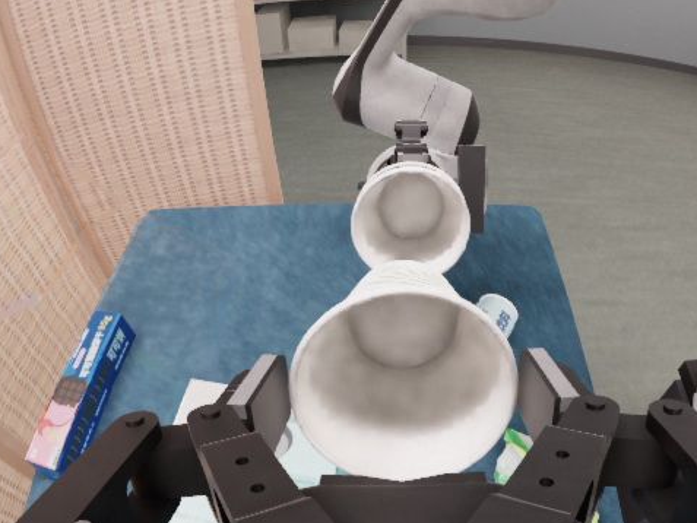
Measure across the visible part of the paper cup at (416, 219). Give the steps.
Real span ≈ 7.2 cm
Endpoints: (350, 216), (470, 223)
Span in the image = √((470 - 350)² + (223 - 216)²) = 120 px
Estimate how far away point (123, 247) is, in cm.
100.3
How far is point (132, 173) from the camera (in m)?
0.878
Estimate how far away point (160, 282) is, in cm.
65.6
